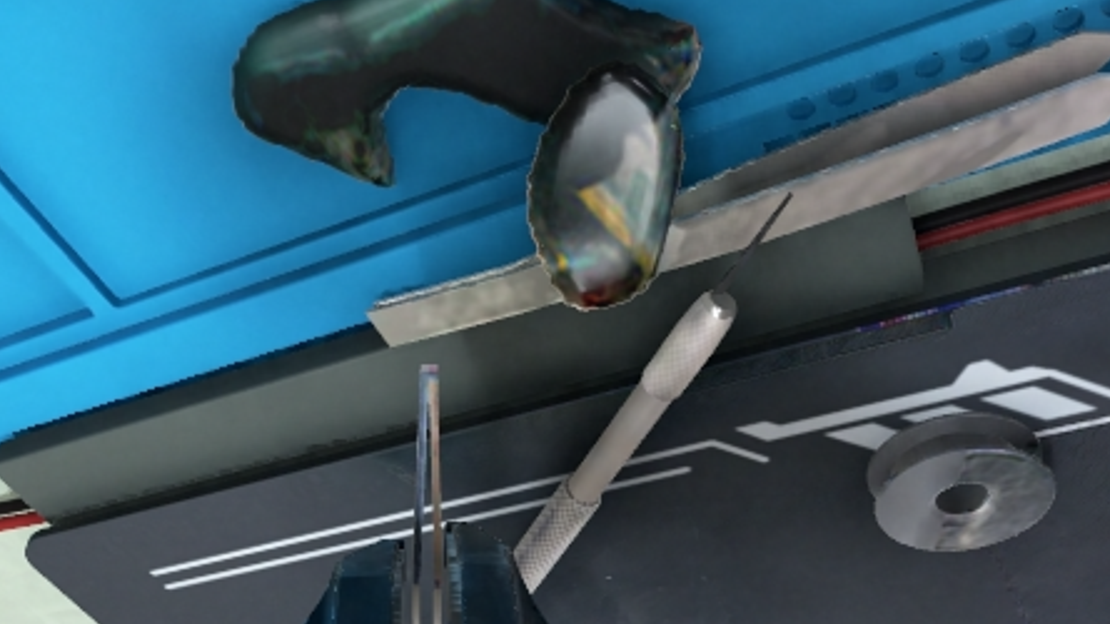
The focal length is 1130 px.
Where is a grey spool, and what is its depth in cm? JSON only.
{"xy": [924, 470], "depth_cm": 19.8}
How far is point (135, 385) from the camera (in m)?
0.230
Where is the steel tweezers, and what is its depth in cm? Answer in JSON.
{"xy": [986, 133], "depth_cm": 16.7}
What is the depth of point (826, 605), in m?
0.244
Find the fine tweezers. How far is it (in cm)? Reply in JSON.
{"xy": [432, 393], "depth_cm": 13.7}
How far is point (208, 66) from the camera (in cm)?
18.5
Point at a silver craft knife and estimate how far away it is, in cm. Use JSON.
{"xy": [589, 487], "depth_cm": 21.2}
